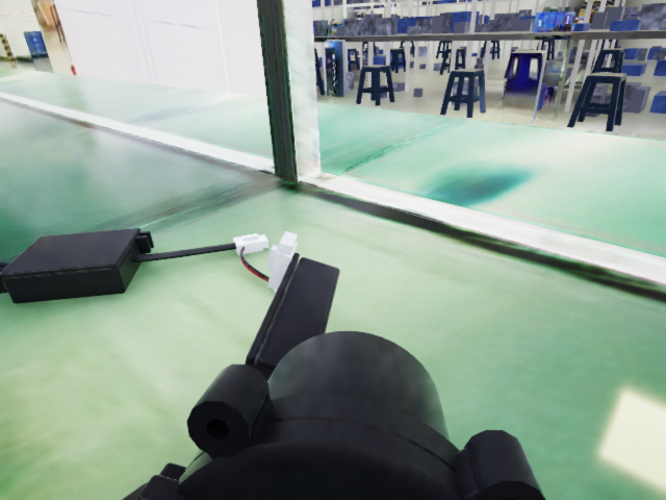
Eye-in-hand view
[INFO] pixel [125, 265] observed depth: 28.8 centimetres
[INFO] far object pixel [393, 486] vs pixel [260, 339]: pixel [260, 339]
[INFO] nearest to cam (pixel [438, 404]|pixel [242, 403]): pixel [242, 403]
[INFO] real distance pixel [326, 270] to pixel [261, 492]: 13.1 centimetres
[INFO] point-to-point distance pixel [438, 404]–pixel [242, 403]: 6.3 centimetres
[INFO] pixel [326, 270] compared to pixel [261, 492], nearer: pixel [261, 492]
[INFO] pixel [260, 339] → pixel [125, 265] length: 18.4 centimetres
